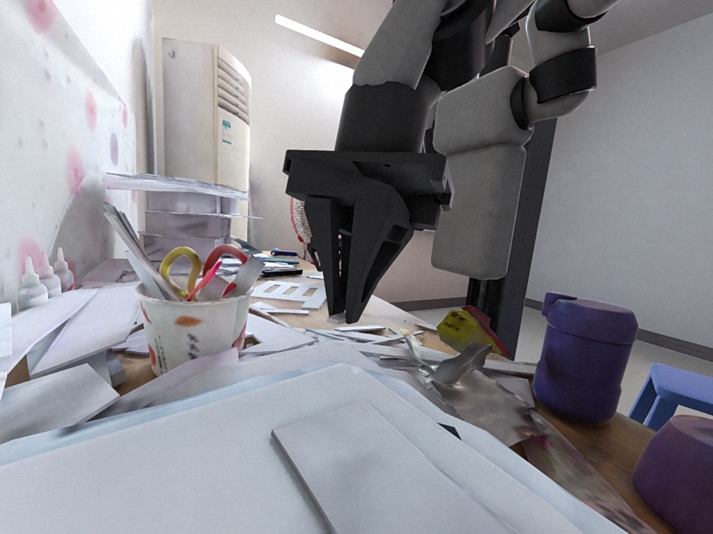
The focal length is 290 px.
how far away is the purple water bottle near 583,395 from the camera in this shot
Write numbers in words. two hundred eighty-three millimetres
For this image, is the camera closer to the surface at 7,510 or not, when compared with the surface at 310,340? yes
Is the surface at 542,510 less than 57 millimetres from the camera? no
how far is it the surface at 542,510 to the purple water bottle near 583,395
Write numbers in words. two hundred two millimetres
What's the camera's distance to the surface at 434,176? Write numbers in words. one hundred forty-six millimetres
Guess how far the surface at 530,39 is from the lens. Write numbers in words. five hundred six millimetres
